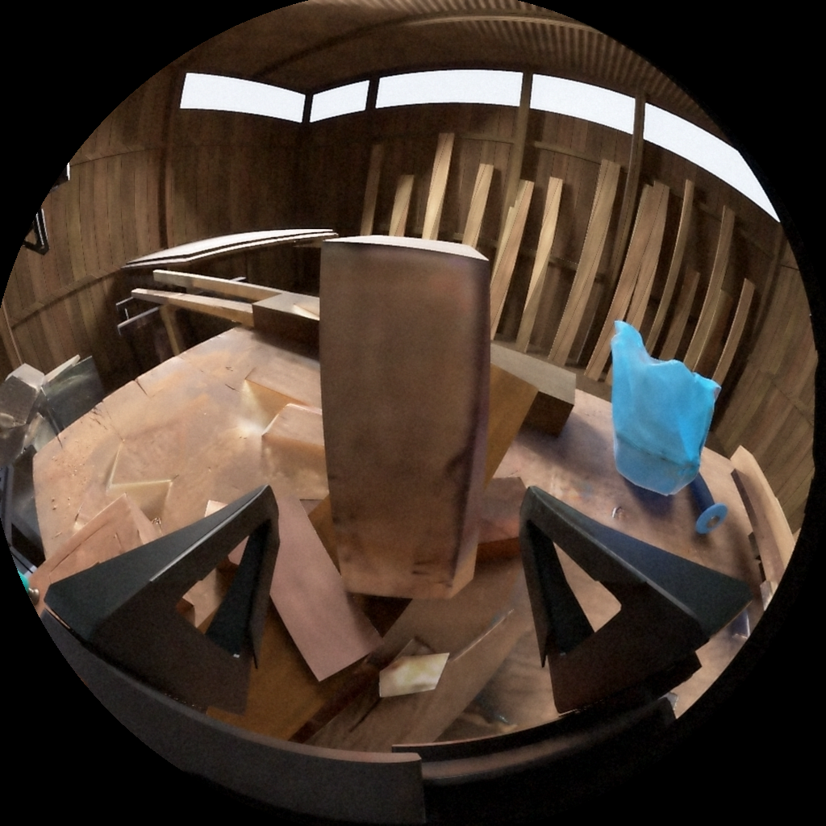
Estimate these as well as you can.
Straight-line range from the fingertips to the blue plastic bag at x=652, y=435: 0.36 meters.
Measured left/right from the fingertips, the point at x=655, y=447 sits 0.31 meters right.
Distance from the fingertips to the point at x=627, y=478: 0.40 meters.
Compared with the fingertips, the point at x=635, y=365 sits off to the side by 0.30 meters right.
